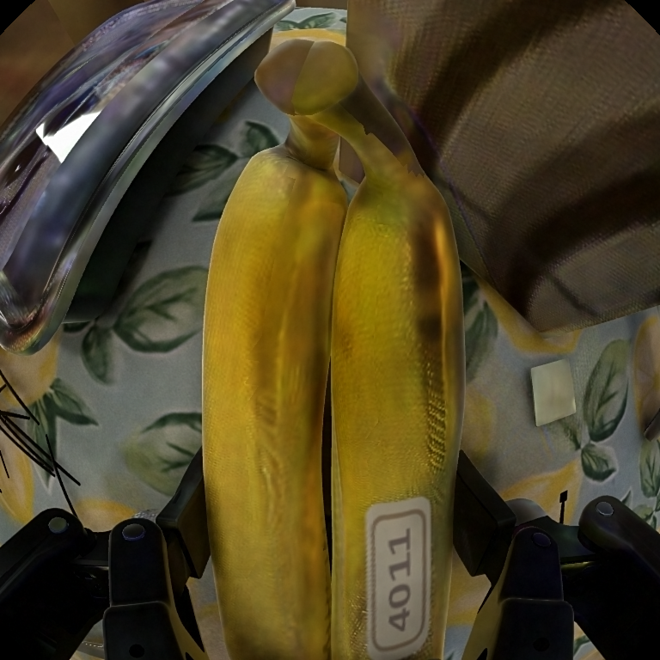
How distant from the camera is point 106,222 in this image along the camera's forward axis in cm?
7.0

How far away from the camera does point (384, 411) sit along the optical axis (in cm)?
6.4

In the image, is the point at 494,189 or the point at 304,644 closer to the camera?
the point at 304,644

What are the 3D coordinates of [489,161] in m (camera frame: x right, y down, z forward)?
(0.042, -0.044, 0.064)

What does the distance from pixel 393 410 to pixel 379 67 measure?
8.8 cm

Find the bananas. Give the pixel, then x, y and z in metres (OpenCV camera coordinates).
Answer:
(270, 321), at (-0.012, -0.002, 0.061)

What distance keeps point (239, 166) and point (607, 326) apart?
19.0cm

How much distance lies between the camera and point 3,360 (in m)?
0.100

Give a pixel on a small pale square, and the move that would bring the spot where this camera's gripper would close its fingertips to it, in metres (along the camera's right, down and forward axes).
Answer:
(559, 384), offset (0.092, -0.025, 0.002)

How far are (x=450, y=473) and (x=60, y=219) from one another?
131mm

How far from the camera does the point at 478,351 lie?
10.5cm

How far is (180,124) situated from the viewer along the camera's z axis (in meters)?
0.092

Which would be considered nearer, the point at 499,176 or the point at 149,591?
the point at 149,591

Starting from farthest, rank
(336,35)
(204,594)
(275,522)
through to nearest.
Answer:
1. (336,35)
2. (204,594)
3. (275,522)

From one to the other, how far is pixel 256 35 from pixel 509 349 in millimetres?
173

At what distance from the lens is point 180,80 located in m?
0.076

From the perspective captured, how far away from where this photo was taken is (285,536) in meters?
0.060

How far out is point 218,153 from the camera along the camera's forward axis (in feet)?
0.394

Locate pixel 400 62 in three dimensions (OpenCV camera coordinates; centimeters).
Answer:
(1.8, -6.7, 5.4)
